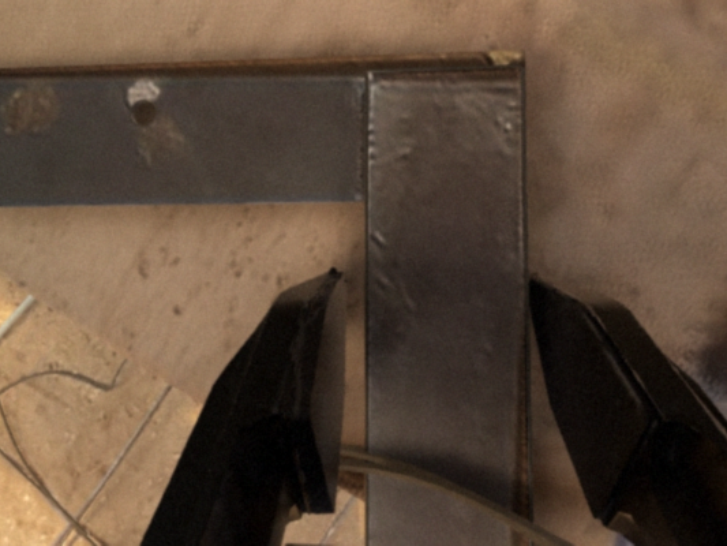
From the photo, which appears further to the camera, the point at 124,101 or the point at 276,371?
the point at 124,101

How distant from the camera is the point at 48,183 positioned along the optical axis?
0.355 feet

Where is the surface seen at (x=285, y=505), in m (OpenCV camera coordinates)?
(-0.011, 0.034, 0.059)

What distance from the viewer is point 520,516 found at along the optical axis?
0.281 feet

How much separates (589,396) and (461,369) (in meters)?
0.027

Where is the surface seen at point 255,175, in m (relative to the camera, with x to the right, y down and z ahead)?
(-0.027, -0.025, 0.103)

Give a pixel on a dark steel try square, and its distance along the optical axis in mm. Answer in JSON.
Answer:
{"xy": [281, 116], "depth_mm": 103}

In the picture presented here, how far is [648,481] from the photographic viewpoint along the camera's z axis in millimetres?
54

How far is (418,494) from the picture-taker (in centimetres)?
8.9

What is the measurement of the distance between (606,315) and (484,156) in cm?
4.3

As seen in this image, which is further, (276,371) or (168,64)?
(168,64)

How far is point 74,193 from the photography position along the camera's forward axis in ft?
0.352

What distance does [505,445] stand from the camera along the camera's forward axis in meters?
0.088

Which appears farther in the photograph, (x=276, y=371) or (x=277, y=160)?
(x=277, y=160)

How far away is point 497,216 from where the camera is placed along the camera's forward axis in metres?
0.090

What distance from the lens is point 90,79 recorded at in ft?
0.355

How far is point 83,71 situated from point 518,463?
0.144 meters

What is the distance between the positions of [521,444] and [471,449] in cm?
1.1
